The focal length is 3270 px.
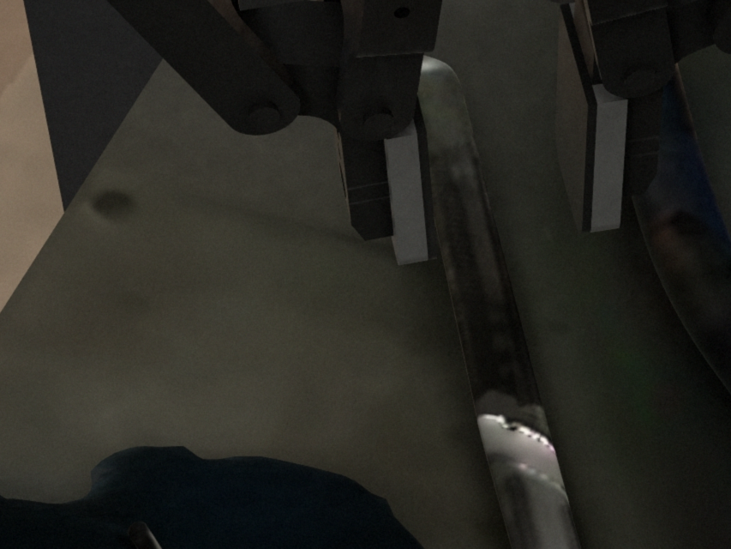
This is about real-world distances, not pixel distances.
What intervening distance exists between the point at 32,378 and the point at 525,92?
118mm

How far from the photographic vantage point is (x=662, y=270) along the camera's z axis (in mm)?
607

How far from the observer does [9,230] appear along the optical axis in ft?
3.420

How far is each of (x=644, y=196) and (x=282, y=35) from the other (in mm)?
119

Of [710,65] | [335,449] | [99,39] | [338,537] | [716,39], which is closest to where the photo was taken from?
[716,39]

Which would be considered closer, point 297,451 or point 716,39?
point 716,39

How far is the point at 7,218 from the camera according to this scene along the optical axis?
104.6 cm

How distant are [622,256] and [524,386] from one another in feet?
0.149

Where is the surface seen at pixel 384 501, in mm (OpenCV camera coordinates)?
(3, 39, 559)

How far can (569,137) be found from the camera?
0.554 meters

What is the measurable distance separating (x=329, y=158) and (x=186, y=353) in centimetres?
5.6

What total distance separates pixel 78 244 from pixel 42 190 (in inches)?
16.71

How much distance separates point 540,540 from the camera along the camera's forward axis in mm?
571

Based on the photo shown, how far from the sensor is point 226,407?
1.985ft

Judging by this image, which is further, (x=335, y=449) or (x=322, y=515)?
(x=335, y=449)

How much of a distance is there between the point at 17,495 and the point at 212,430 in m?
0.038

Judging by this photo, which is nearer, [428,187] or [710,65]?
[428,187]

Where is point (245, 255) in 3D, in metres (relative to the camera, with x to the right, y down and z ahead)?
(-0.023, -0.004, 0.630)

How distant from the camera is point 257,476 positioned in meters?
0.564

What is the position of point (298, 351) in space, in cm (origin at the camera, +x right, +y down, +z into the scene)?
(-1.3, 1.4, 61.3)

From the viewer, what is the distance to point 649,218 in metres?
0.611

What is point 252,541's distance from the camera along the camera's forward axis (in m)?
0.554

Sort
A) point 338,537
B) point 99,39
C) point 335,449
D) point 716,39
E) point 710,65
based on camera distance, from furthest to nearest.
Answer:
point 99,39, point 710,65, point 335,449, point 338,537, point 716,39
